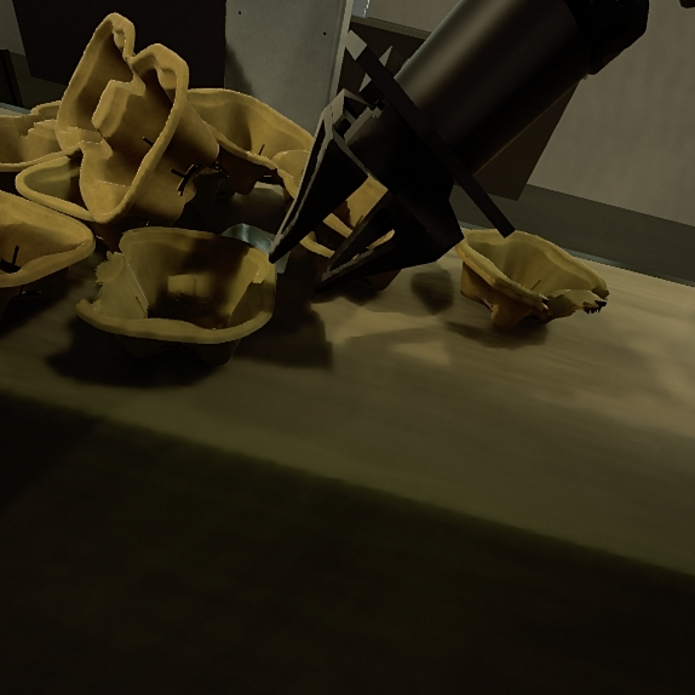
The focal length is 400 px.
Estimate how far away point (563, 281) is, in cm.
34.0
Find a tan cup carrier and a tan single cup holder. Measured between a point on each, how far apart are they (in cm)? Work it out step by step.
Tan cup carrier: pixel (177, 143), depth ≈ 23.6 cm
Tan single cup holder: pixel (145, 273), depth ≈ 26.7 cm
Offset in the image plane ≈ 7.7 cm
Depth offset = 26.7 − 23.6 = 3.1 cm
Total distance = √(offset in the image plane² + depth offset²) = √(7.7² + 3.1²) = 8.3 cm
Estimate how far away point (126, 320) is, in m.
0.195
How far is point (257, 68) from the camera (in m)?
0.671
